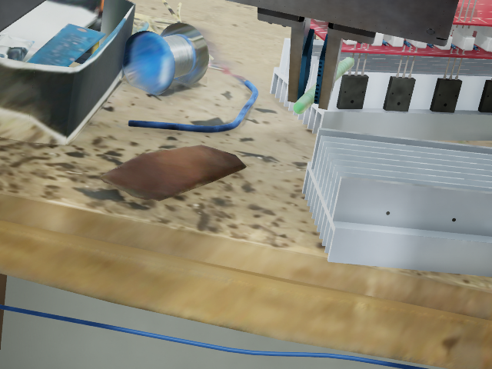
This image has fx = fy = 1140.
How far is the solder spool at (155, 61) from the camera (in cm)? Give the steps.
Actual size ≈ 7.1 cm
Opposite edges: (123, 69), (208, 48)
Size in pixels = √((208 - 123)² + (69 - 48)²) = 88 px
Distance = focal length × actual size / size in pixels = 1140 × 7.1 / 88 = 92.0 cm
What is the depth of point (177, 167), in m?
0.76
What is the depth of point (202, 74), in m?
0.93
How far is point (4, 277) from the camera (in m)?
1.54
